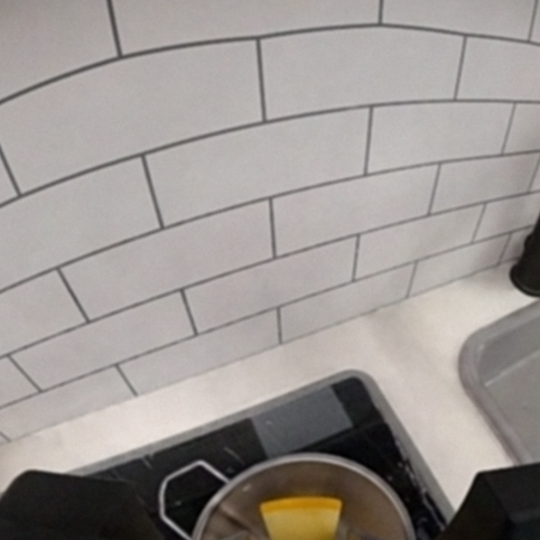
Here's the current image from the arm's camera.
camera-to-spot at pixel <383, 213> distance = 212 mm
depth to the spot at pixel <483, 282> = 285 mm
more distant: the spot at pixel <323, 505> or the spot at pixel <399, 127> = the spot at pixel <399, 127>
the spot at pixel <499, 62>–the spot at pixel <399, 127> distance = 71 mm
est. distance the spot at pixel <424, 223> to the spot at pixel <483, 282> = 100 mm
